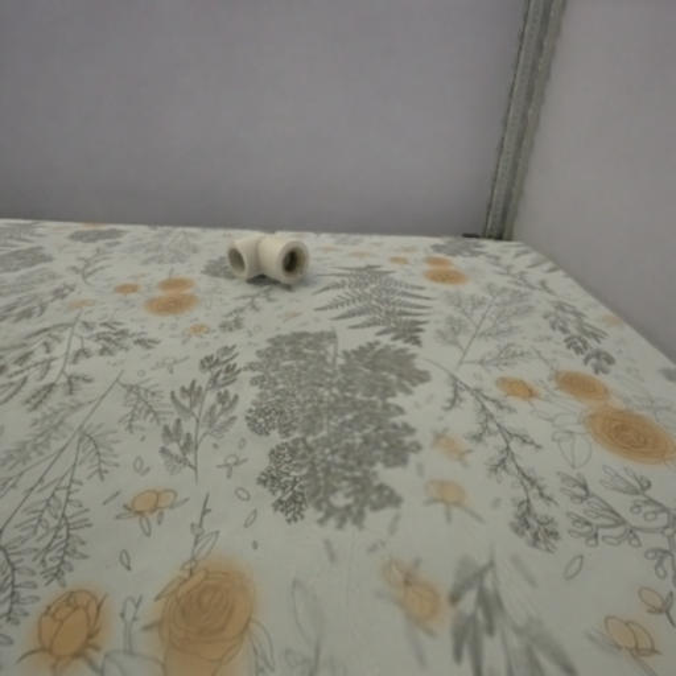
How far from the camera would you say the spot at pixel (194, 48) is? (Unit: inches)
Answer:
19.2
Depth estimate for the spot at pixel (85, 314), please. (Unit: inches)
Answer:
12.1
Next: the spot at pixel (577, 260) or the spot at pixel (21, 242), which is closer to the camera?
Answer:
spot at pixel (577, 260)
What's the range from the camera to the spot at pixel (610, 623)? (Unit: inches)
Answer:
5.2
